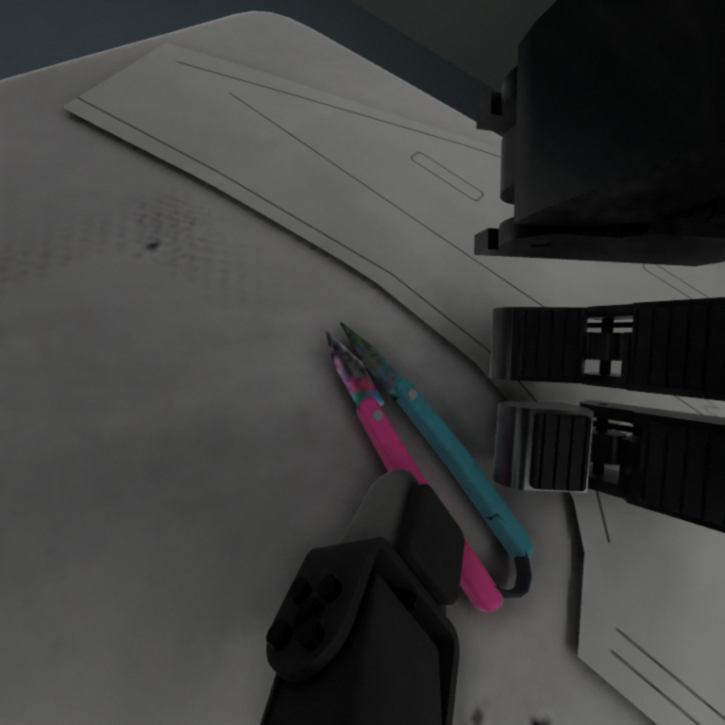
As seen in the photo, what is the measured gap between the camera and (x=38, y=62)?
4.303ft

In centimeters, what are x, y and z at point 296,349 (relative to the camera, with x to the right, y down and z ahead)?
(-2.2, -0.4, 12.9)

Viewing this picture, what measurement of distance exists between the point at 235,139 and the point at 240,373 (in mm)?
119

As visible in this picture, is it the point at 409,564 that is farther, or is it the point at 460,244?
the point at 460,244

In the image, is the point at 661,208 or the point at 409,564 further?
the point at 409,564

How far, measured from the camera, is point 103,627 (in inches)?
3.28

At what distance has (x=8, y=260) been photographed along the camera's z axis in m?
0.121

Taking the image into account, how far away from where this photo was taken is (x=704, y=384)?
0.091 m

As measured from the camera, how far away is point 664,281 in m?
0.193

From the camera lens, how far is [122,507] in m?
0.095

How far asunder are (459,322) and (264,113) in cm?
14.3

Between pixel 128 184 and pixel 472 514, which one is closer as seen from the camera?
pixel 472 514

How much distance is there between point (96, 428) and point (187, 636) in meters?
0.058

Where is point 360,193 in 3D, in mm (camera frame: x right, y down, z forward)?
(-1, -77, 173)

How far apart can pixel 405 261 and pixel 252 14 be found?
0.715 feet

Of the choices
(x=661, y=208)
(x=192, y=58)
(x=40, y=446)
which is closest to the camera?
(x=661, y=208)

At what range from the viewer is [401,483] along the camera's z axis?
0.088m

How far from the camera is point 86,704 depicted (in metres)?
0.077

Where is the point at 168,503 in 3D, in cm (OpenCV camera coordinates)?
(-5.0, 3.7, 9.8)

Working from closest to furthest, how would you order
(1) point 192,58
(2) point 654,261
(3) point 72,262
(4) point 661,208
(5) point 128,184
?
(4) point 661,208 < (2) point 654,261 < (3) point 72,262 < (5) point 128,184 < (1) point 192,58

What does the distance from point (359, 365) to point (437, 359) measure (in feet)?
0.111

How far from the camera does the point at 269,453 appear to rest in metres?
0.110
